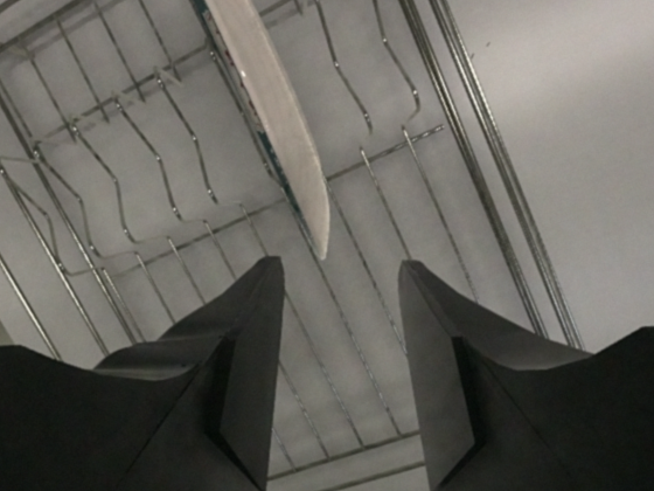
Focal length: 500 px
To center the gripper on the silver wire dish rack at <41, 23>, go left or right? Left.
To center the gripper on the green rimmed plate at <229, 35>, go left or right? Left.
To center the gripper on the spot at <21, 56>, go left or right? Left.
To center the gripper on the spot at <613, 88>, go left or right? Right.
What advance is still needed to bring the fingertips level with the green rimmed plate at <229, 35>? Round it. About 0.07 meters.
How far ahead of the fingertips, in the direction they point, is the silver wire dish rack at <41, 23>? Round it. About 0.24 meters.
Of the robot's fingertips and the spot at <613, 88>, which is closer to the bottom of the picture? The robot's fingertips.
